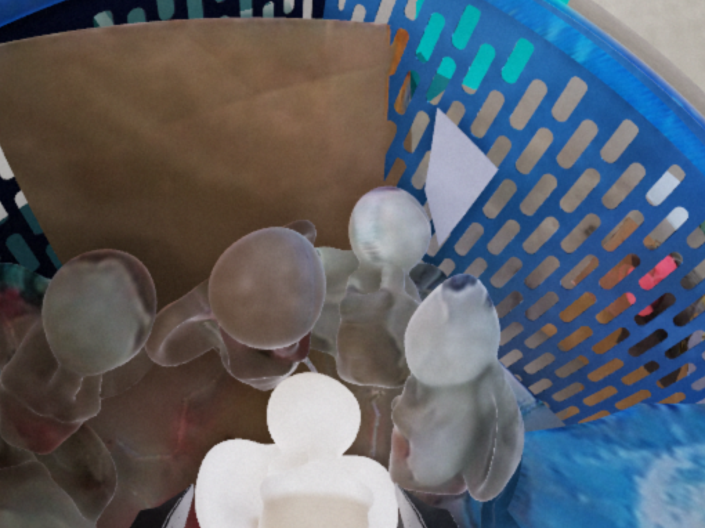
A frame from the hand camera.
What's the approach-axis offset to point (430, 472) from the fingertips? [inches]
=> About 0.4 inches.
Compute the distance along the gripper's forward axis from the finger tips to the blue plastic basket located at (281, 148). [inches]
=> About 1.0 inches.
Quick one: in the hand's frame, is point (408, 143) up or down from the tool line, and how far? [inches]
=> Up by 6.5 inches.
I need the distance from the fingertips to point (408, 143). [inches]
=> About 8.0 inches.
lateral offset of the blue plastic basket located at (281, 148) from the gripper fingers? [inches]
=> Left by 0.2 inches.
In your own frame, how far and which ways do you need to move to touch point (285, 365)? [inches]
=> Left by 0.2 inches; up by 1.9 inches; forward by 1.0 inches.
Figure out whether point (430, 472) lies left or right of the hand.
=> Right.
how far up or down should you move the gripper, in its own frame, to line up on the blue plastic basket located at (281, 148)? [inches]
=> Up by 5.8 inches.
